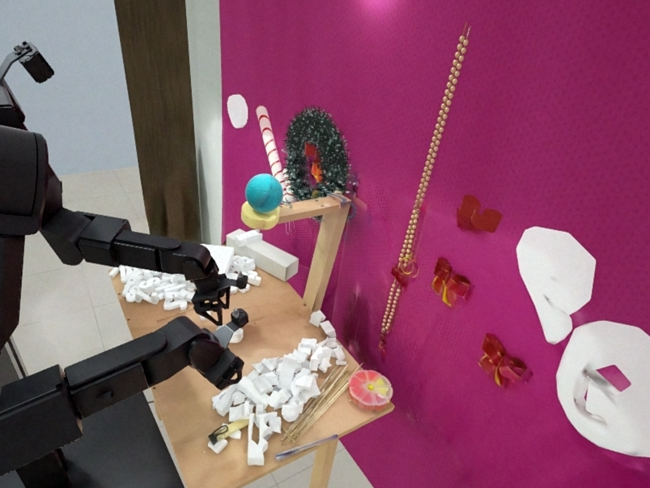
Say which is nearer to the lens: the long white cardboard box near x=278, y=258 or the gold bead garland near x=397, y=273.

the gold bead garland

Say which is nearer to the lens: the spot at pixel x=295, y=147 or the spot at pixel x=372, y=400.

the spot at pixel x=372, y=400

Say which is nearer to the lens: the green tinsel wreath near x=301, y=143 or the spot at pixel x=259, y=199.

the spot at pixel x=259, y=199

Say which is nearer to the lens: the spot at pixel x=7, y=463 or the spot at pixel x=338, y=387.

the spot at pixel x=7, y=463

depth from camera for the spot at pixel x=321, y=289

123 centimetres

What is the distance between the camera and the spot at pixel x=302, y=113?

124 centimetres

